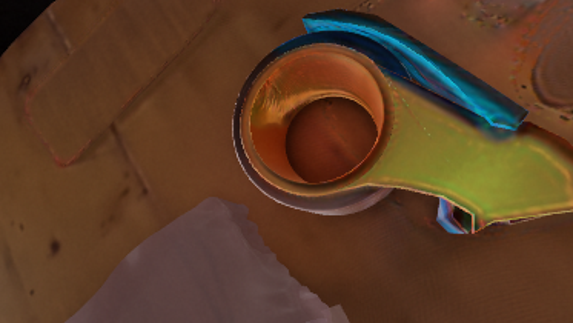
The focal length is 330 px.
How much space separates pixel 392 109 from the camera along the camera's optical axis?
14.7cm

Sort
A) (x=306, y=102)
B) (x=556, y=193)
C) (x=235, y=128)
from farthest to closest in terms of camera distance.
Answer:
(x=306, y=102)
(x=235, y=128)
(x=556, y=193)

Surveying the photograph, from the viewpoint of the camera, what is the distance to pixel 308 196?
15.5cm

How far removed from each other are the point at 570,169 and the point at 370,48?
0.099m

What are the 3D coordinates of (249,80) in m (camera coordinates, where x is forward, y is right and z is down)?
(0.180, -0.019, -0.045)

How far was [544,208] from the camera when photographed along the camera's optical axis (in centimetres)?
12.2

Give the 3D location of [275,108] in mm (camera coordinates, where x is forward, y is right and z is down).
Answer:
(192, -5, -32)

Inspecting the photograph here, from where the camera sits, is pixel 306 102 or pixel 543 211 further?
pixel 306 102

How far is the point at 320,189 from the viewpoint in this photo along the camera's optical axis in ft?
0.494

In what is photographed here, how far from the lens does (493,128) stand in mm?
133

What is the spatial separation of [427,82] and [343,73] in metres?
0.044

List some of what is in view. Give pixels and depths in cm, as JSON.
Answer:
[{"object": "tape dispenser", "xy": [532, 174], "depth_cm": 12.5}]

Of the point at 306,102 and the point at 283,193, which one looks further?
the point at 306,102

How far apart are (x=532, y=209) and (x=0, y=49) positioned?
638 millimetres

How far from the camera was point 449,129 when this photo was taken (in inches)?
5.44

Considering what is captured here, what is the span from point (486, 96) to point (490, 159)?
0.089ft

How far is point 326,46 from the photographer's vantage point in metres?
0.164

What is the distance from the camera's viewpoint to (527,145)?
0.419 ft
